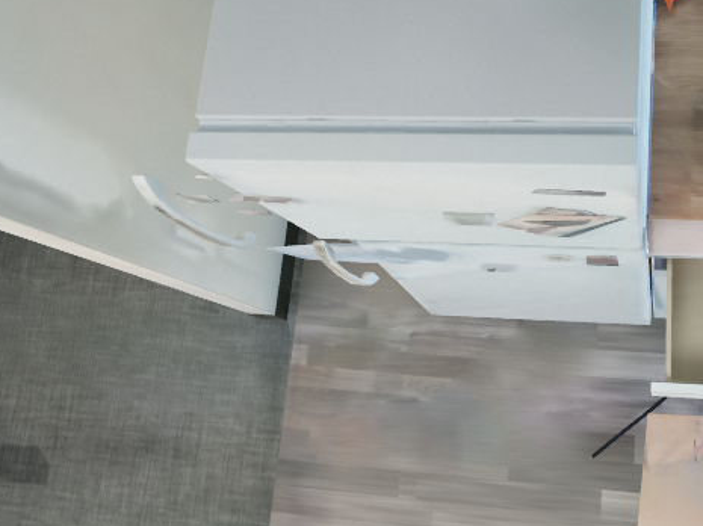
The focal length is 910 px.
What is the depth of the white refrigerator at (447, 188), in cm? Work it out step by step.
Real size ~ 66.2 cm
Edges: (232, 187), (640, 190)
Size in the image = sqrt((640 - 232)**2 + (190 - 187)**2) = 408 px
Depth = focal length * real size / size in the image = 910 * 66.2 / 408 = 147.7 cm
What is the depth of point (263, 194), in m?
1.54
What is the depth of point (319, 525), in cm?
287.5
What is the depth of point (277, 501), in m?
2.92
